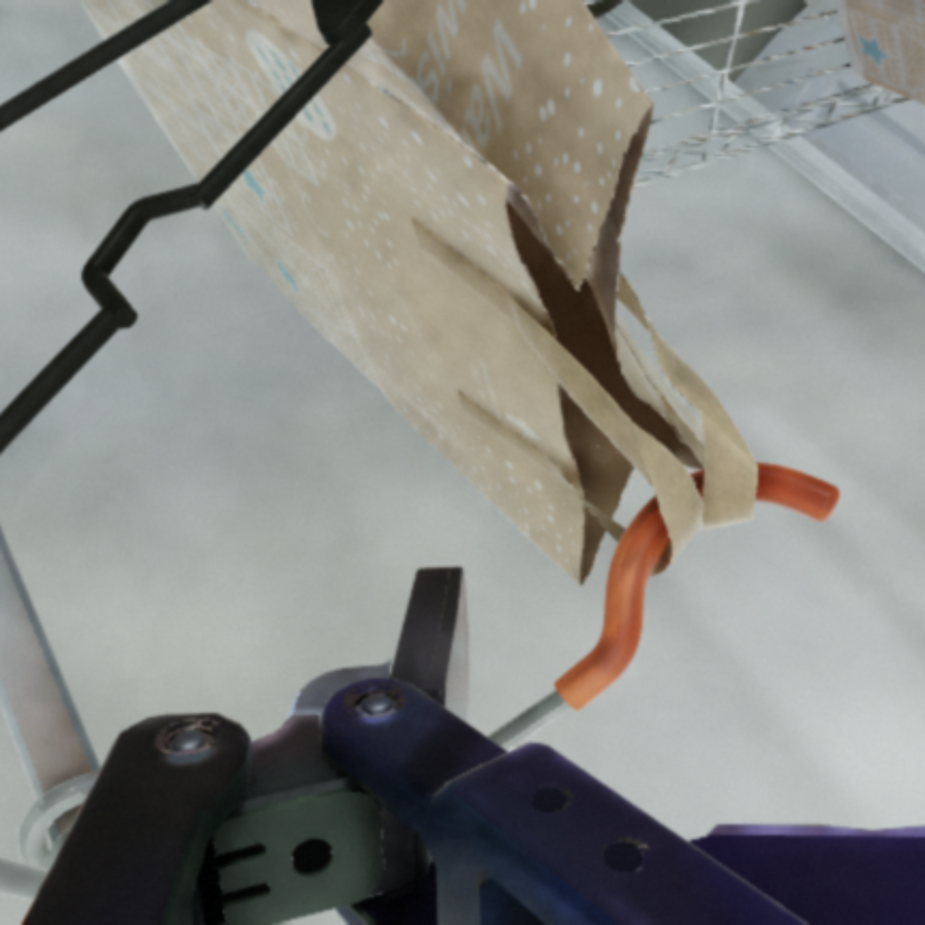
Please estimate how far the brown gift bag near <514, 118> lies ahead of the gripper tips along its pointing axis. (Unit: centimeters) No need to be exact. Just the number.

23

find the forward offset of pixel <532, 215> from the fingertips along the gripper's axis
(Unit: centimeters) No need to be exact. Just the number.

17

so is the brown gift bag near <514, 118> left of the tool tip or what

yes

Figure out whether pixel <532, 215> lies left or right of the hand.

left

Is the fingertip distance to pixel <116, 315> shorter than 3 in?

no

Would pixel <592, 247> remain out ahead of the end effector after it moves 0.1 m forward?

yes

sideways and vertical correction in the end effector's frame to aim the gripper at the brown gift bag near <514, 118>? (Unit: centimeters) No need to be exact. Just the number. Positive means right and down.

(-4, -8)

